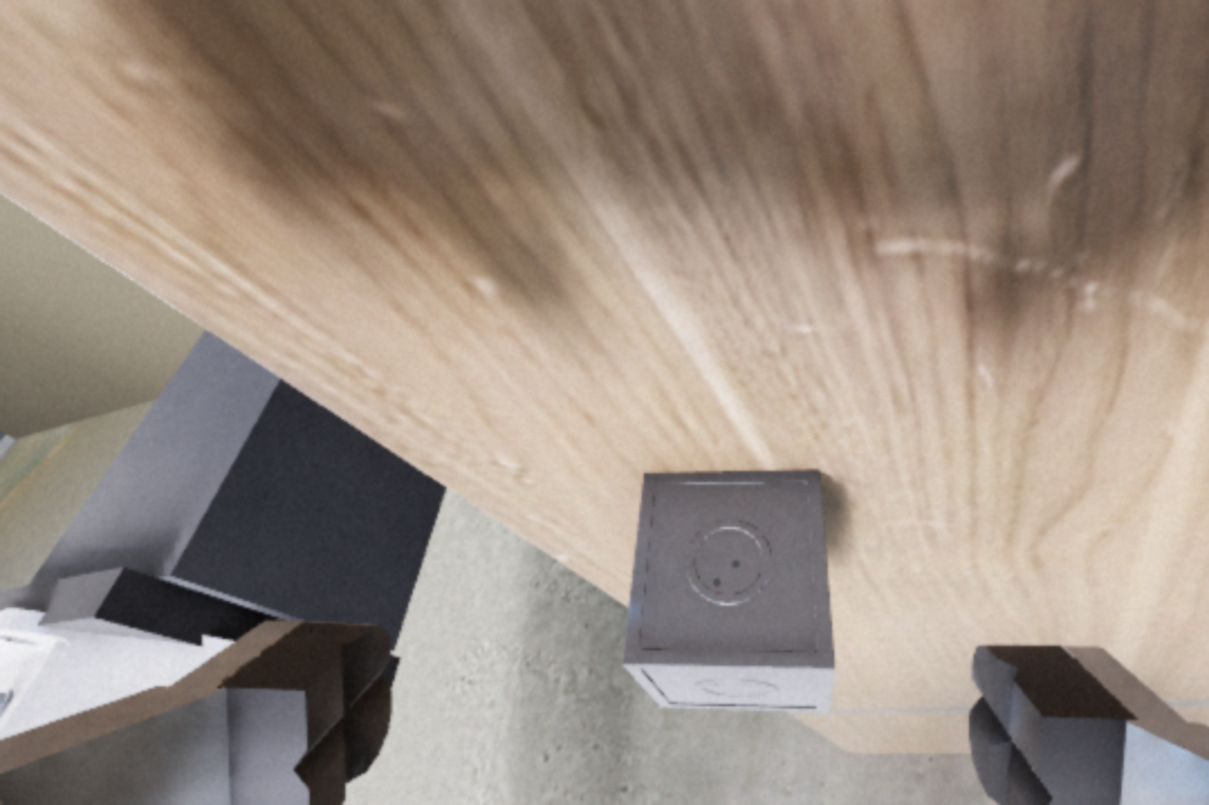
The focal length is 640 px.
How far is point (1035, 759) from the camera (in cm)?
6.6
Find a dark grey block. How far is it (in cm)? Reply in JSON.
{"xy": [694, 570], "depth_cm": 17.3}
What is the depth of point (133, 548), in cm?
33.2
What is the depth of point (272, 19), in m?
0.092
